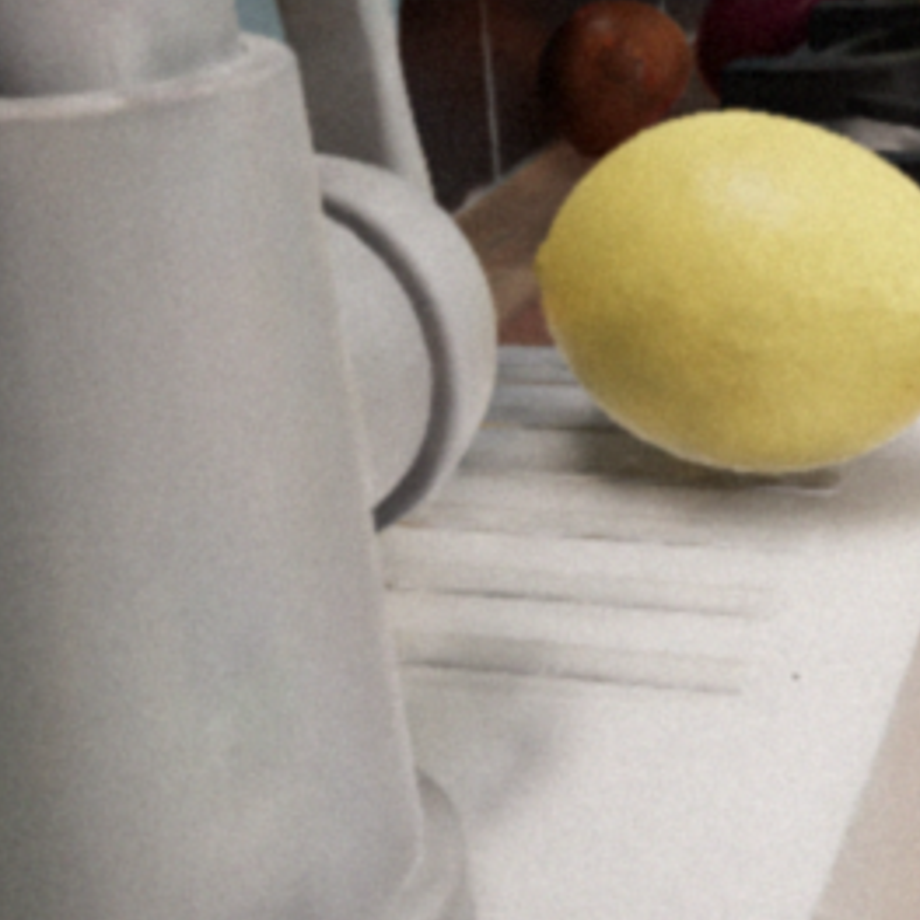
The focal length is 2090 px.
estimated depth of the brownish-orange vegetable at pixel <631, 43> = 43.3 centimeters.
the lemon observed depth = 24.1 centimeters.
width (the lemon) = 5.0 centimeters.
